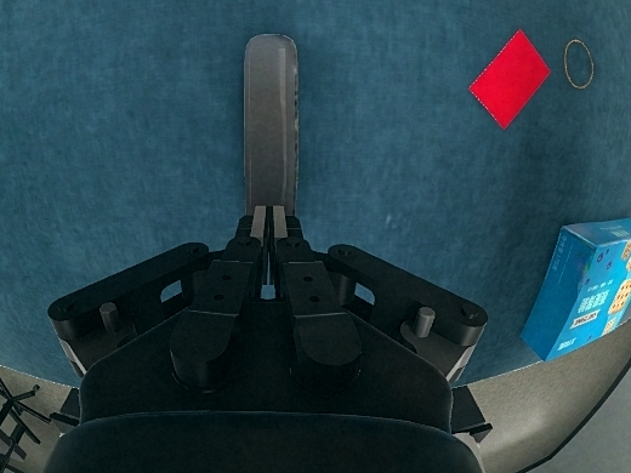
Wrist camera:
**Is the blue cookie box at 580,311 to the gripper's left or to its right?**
Right.

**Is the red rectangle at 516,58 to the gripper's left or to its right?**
Right.

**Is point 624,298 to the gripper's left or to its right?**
Right.

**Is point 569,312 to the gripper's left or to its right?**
Right.

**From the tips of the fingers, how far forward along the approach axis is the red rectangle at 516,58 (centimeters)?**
5.8 cm.

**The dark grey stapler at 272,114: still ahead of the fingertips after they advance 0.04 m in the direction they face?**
No.

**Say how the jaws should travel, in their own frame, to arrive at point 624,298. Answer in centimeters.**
41.6 cm to the right, 11.1 cm down and 1.1 cm forward.

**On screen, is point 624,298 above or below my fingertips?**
Below.

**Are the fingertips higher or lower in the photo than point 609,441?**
Higher.

